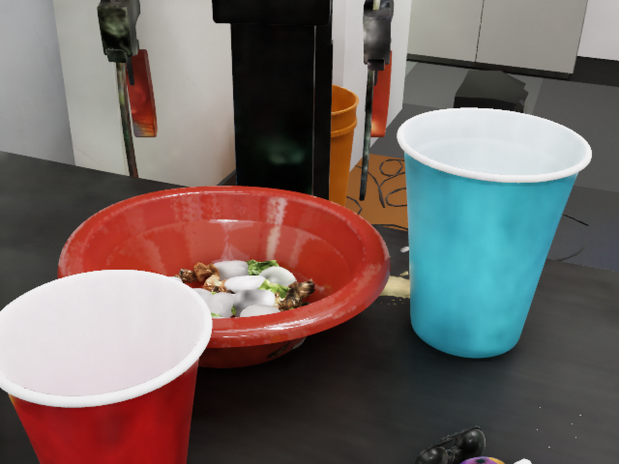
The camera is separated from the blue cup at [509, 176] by 332 mm.
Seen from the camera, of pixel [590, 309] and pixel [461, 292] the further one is pixel [590, 309].
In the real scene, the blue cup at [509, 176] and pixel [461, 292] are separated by 74 mm, point to point.
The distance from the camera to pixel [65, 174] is 605 mm.
